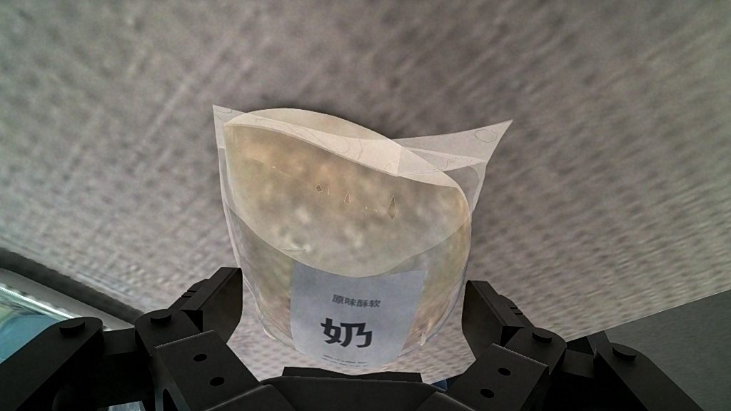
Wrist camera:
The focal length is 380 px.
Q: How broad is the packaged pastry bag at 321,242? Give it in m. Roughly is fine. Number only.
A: 0.08
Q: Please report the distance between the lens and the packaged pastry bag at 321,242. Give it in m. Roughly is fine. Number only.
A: 0.12
